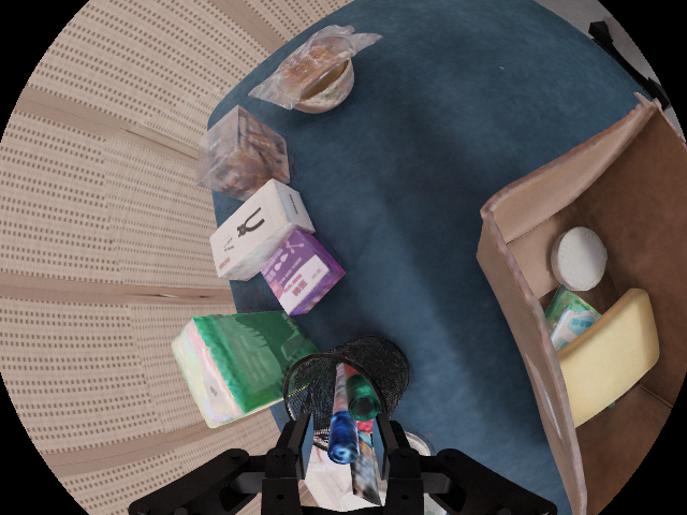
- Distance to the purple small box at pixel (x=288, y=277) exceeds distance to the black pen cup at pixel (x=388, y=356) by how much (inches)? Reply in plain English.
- It's 2.5 inches farther away.
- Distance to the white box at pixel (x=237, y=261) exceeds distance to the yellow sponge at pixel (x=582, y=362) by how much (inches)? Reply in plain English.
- It's 6.5 inches farther away.
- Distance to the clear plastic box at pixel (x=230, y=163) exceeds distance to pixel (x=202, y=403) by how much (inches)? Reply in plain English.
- It's 3.1 inches farther away.
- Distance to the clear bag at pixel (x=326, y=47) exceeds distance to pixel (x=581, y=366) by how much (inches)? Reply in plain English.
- It's 4.7 inches farther away.
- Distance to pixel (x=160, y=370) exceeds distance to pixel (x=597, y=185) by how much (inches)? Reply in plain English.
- It's 18.9 inches farther away.
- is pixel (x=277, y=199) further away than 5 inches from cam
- yes
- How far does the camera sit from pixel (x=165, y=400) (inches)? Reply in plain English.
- That's 22.2 inches.
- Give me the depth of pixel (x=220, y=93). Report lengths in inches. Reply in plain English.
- Around 25.4 inches.
